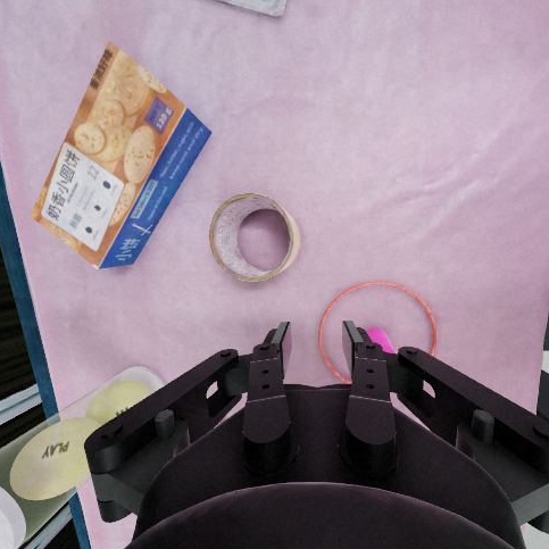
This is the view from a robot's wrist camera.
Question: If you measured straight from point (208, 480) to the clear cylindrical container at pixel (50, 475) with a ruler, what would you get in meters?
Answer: 0.266

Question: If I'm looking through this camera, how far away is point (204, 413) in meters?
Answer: 0.092

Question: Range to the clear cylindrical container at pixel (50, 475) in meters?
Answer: 0.212

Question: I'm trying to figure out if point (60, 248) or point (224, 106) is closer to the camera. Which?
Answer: point (224, 106)

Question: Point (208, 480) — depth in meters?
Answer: 0.052

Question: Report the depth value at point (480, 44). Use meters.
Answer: 0.198

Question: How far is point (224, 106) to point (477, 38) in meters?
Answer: 0.273

